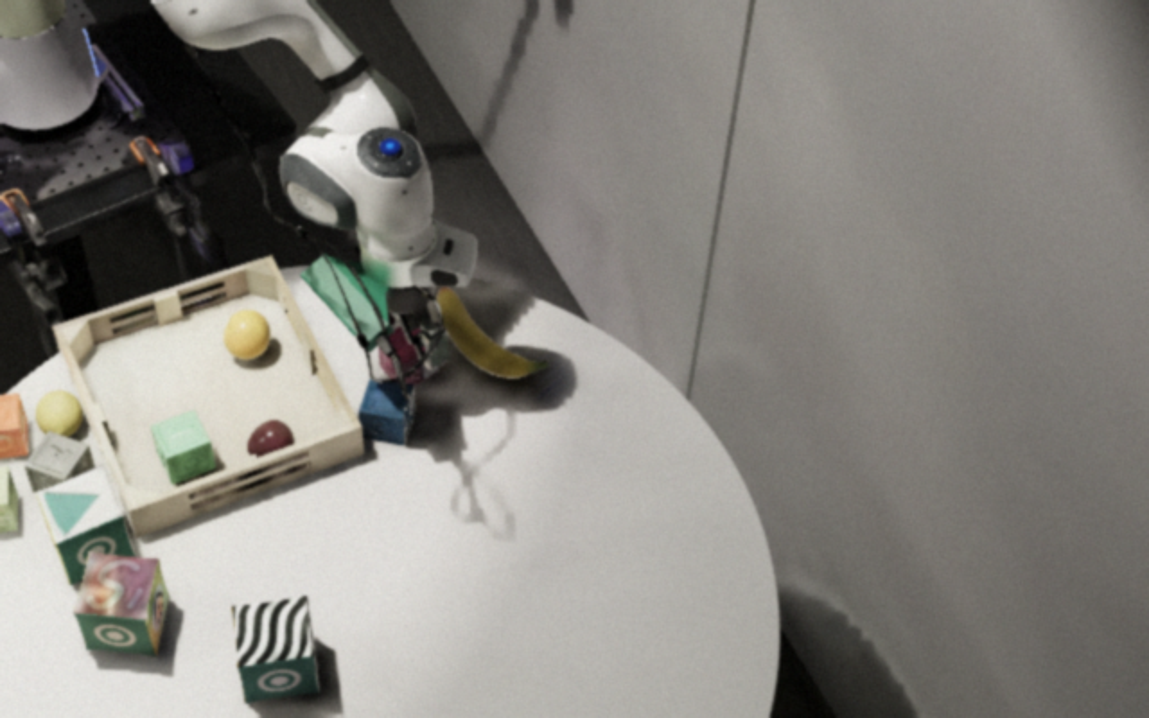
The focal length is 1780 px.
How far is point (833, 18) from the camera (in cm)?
208.3
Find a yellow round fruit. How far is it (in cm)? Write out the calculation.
Pixel: (237, 341)
Opposite edges: (222, 334), (271, 334)
Size in pixels = 271 - 222 = 49 px
Physical size ≈ 5.8 cm
Distance from the camera = focal length × physical size / size in pixels = 1780 × 5.8 / 49 = 210.7 cm
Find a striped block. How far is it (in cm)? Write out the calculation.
Pixel: (293, 670)
Opposite edges: (268, 601), (281, 696)
Size in pixels = √((281 - 268)² + (696 - 601)²) = 96 px
Physical size ≈ 10.2 cm
Distance from the camera = focal length × physical size / size in pixels = 1780 × 10.2 / 96 = 189.1 cm
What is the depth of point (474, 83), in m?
3.40
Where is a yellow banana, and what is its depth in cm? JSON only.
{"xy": [469, 338], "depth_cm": 217.8}
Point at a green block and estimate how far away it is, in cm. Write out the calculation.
Pixel: (176, 437)
Opposite edges: (172, 417), (194, 475)
Size in pixels = √((194 - 172)² + (475 - 417)²) = 62 px
Physical size ≈ 7.2 cm
Distance from the camera = focal length × physical size / size in pixels = 1780 × 7.2 / 62 = 206.7 cm
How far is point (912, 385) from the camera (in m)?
2.18
